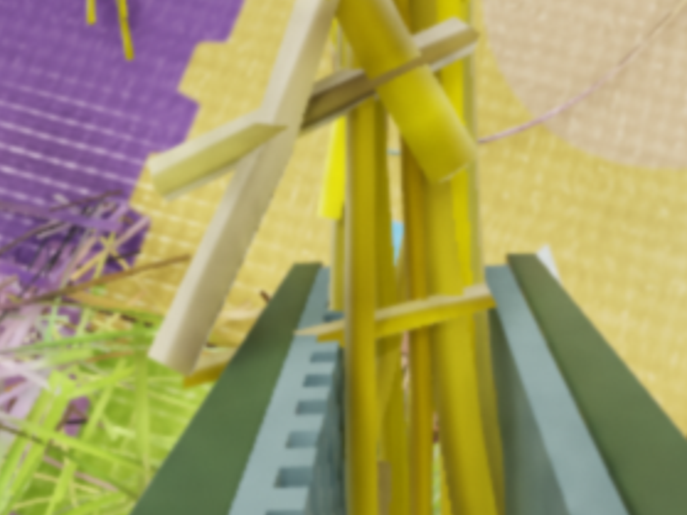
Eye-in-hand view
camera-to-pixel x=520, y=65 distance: 31.0 cm
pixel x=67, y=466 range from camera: 26.0 cm
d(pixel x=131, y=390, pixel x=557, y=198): 19.6 cm
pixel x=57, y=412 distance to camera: 25.8 cm
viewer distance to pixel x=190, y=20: 33.5 cm
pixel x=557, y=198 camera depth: 28.8 cm
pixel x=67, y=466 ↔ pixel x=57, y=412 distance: 2.1 cm
